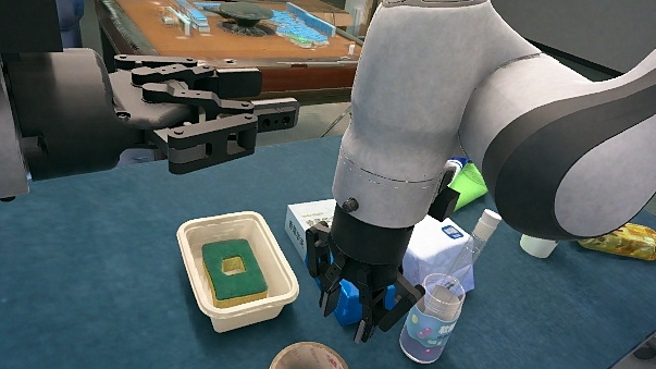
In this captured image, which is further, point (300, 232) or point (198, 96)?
point (300, 232)

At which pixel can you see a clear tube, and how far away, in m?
(462, 260), 0.506 m

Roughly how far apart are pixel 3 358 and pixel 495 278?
26.96 inches

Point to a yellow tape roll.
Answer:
(323, 356)

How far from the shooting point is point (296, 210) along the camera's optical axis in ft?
2.320

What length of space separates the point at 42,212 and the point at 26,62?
548 millimetres

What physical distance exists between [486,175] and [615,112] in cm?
8.0

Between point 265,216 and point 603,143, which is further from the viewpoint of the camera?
point 265,216

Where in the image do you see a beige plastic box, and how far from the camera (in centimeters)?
(195, 237), 63.6 centimeters

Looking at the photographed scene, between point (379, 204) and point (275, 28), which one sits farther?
point (275, 28)

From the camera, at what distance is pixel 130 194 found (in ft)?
2.478

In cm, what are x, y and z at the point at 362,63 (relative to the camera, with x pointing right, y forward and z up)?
(2.5, 31.5, 8.8)

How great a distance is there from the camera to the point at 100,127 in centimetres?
24.2

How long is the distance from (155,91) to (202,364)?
365mm

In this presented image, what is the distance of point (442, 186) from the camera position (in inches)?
16.16

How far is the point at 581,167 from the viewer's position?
237 millimetres

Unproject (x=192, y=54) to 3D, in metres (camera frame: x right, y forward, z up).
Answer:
(-0.445, 1.423, 0.424)

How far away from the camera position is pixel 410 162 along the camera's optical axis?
0.326 meters

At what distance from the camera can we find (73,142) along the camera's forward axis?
23.7 centimetres

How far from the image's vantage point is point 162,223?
0.705 metres
